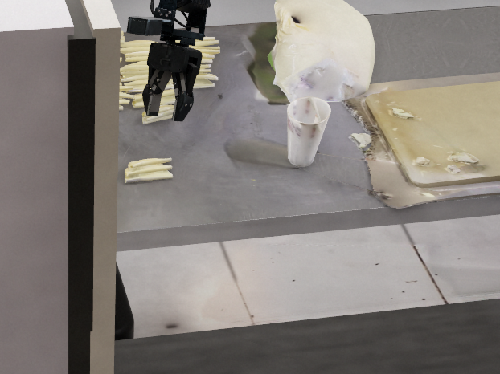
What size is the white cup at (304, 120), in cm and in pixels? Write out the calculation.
Physical size ≈ 12.3 cm
Edges: (290, 161), (313, 97)
Size in pixels = √((313 - 290)² + (161 - 97)²) = 68 px
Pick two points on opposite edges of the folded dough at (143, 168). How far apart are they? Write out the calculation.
Physical size ≈ 8.5 cm
Edges: (124, 171), (171, 166)
Size in pixels = √((171 - 124)² + (171 - 166)²) = 47 px
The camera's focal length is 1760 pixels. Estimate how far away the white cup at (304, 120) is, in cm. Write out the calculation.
Depth = focal length × physical size / size in pixels = 1760 × 12.3 / 68 = 318.4 cm
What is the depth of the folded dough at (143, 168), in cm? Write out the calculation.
Depth = focal length × physical size / size in pixels = 1760 × 8.5 / 47 = 318.3 cm
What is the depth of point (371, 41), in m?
3.451
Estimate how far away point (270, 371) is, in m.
3.841
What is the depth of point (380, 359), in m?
3.895
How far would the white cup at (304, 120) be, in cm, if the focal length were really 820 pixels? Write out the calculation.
Depth = focal length × physical size / size in pixels = 820 × 12.3 / 68 = 148.3 cm
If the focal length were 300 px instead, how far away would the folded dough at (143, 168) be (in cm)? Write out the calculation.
Depth = focal length × physical size / size in pixels = 300 × 8.5 / 47 = 54.3 cm
